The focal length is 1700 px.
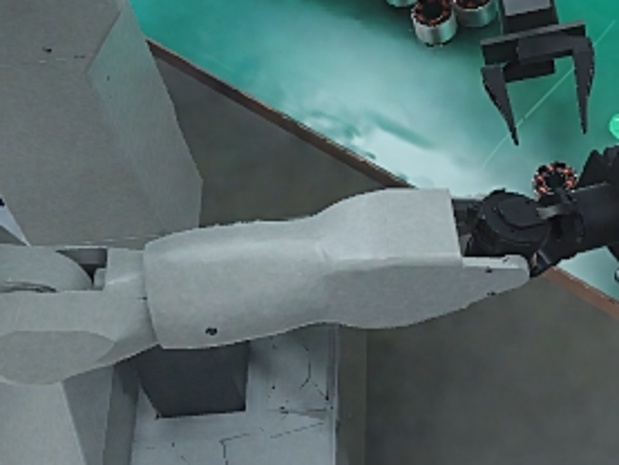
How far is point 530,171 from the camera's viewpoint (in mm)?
1726

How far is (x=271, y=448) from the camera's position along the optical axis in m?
2.173

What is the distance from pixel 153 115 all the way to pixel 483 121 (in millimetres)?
363

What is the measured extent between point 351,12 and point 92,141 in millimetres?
358

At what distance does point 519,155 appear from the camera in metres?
1.741

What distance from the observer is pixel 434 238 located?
1464mm

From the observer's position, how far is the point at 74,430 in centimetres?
207.0

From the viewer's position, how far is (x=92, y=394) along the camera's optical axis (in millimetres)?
2121

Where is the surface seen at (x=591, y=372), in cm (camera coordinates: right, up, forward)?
(40.4, -20.1, 242.5)

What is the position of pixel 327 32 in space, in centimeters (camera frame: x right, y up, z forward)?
(2.0, 22.2, 189.9)

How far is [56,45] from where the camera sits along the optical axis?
161.4 centimetres

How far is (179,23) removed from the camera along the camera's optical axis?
1.957m

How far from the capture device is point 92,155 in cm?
174.5

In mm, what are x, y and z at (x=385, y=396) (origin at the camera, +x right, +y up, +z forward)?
(111, -240, 2474)

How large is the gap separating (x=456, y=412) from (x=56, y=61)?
1013 millimetres
